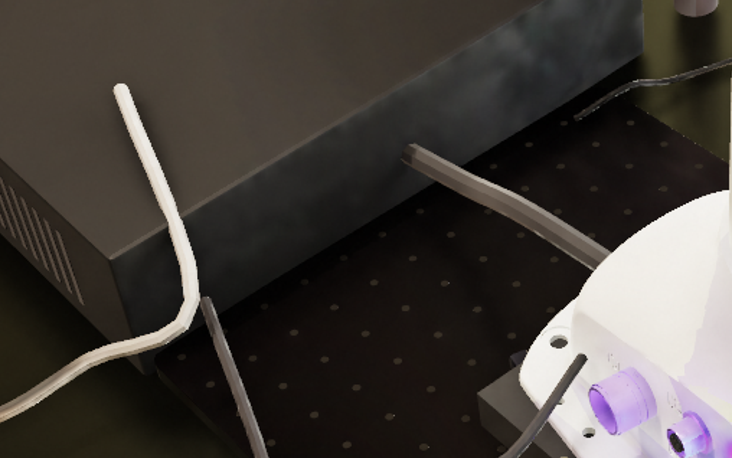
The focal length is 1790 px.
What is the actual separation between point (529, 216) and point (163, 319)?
0.194 meters

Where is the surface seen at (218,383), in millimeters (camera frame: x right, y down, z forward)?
(-74, 77, 891)

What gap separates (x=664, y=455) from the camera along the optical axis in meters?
0.744

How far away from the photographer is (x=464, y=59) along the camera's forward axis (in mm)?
950

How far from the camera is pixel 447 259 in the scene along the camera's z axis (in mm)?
935

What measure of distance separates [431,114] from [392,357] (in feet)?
0.469

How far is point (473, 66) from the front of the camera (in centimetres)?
95.7

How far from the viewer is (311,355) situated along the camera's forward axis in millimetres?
898

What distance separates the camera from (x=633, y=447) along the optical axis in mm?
767

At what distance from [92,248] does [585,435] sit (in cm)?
25.9

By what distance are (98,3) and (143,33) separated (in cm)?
4.4

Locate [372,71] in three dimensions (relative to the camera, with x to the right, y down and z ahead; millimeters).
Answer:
(3, -83, 941)

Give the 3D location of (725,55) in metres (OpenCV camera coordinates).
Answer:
(0.208, -0.100, 1.033)

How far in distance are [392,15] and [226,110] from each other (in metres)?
0.111

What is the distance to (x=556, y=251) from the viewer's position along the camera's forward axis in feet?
3.049

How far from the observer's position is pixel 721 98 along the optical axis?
100.7cm

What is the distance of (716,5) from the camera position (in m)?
1.066

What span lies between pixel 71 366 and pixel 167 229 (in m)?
0.081
